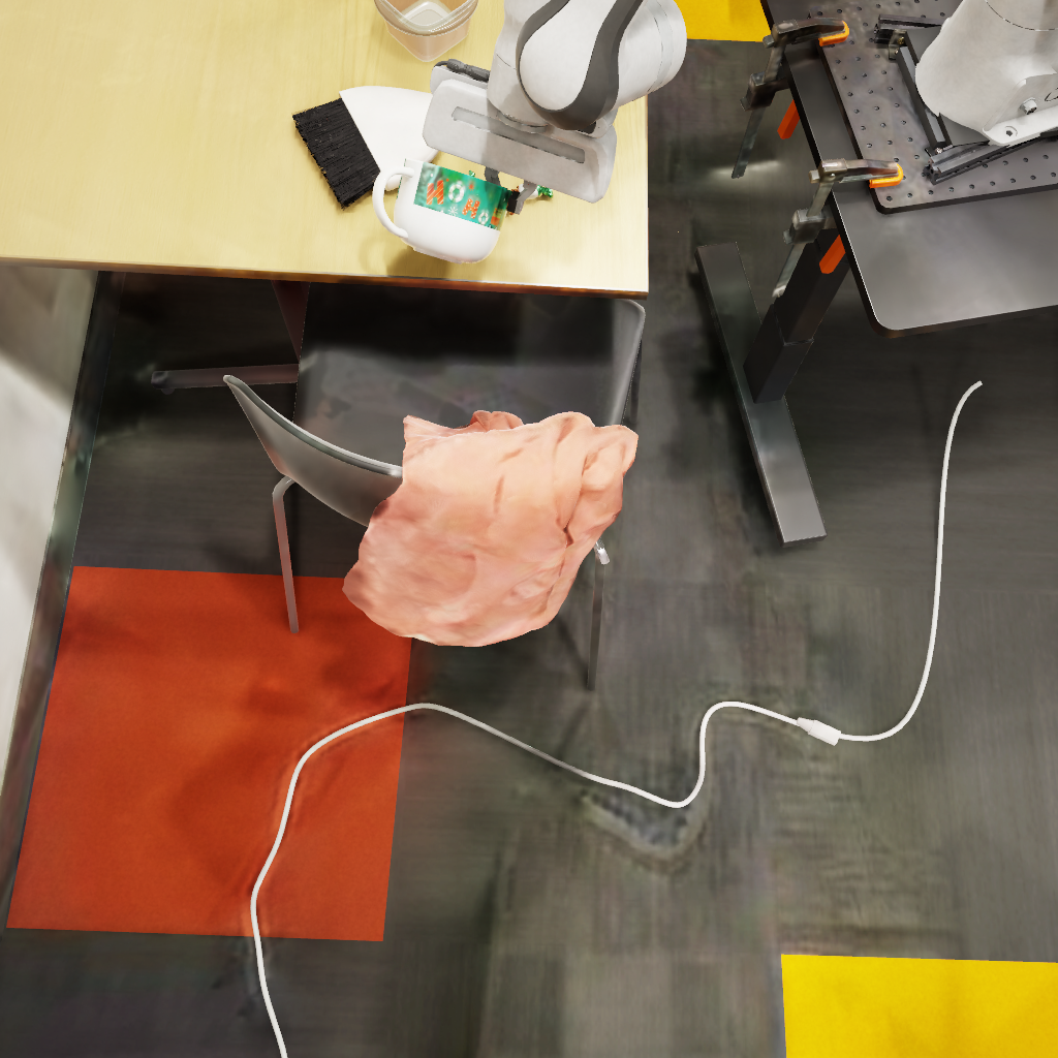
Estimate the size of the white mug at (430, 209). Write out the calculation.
Actual size ≈ 14.1 cm
Opposite edges: (373, 191), (499, 231)
Size in the image = sqrt((499 - 373)^2 + (231 - 191)^2) = 132 px
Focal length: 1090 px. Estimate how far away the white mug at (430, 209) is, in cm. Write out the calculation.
Depth = focal length * actual size / size in the image = 1090 * 14.1 / 132 = 116.4 cm
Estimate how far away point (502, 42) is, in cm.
103.9
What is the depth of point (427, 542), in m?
1.156
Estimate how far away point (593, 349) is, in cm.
153.5
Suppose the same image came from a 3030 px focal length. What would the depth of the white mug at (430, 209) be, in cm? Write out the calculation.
Depth = focal length * actual size / size in the image = 3030 * 14.1 / 132 = 323.7 cm
